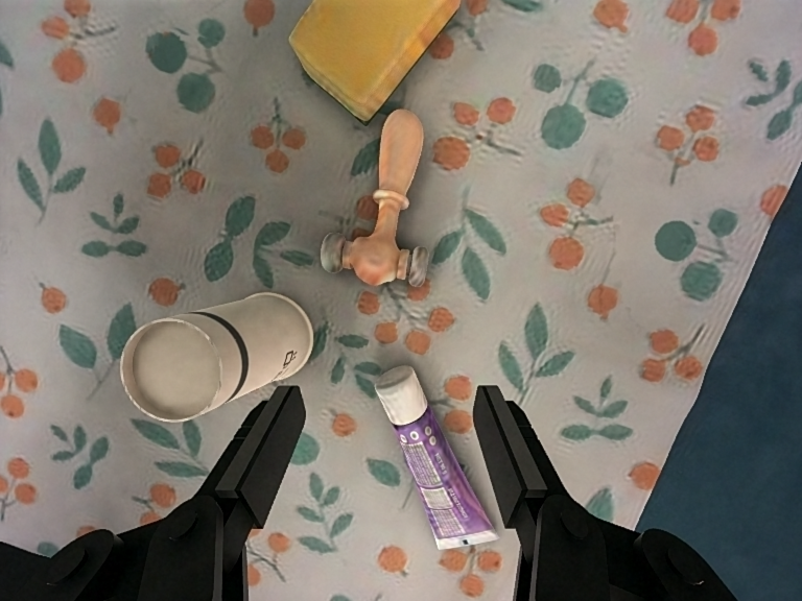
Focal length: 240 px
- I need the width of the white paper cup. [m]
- roughly 0.054 meters
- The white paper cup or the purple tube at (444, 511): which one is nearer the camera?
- The white paper cup is closer to the camera.
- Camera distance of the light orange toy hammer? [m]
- Depth: 0.166 meters.
